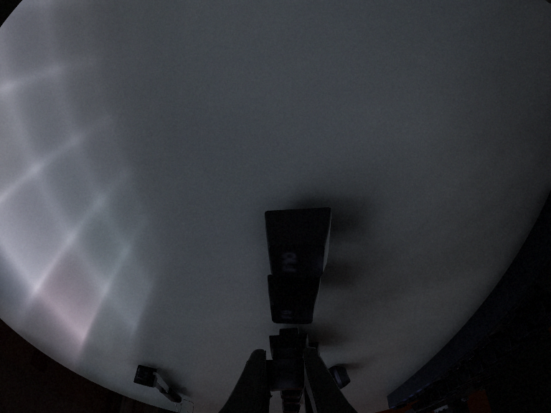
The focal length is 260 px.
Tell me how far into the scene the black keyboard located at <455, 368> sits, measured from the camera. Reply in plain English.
The black keyboard located at <455, 368> lies at roughly 5.0 in from the camera.
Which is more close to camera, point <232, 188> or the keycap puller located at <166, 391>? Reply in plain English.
Of point <232, 188> and the keycap puller located at <166, 391>, the one in front from the camera's view is point <232, 188>.
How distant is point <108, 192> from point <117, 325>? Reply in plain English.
The vector from point <117, 325> to point <108, 192> has a length of 4.0 in.
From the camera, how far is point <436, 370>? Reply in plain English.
The camera is separated from point <436, 370> by 5.8 in.
